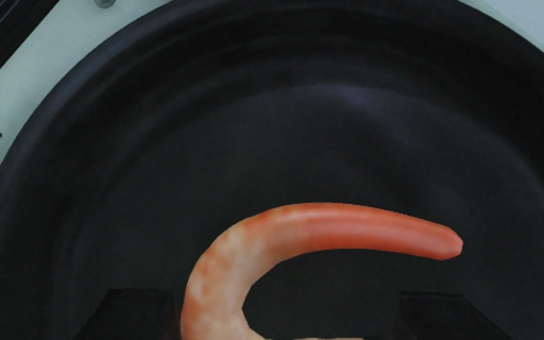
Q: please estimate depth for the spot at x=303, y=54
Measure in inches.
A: 7 in
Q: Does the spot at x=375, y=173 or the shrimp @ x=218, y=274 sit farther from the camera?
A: the spot at x=375, y=173
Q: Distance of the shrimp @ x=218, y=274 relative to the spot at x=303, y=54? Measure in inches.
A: 3 in
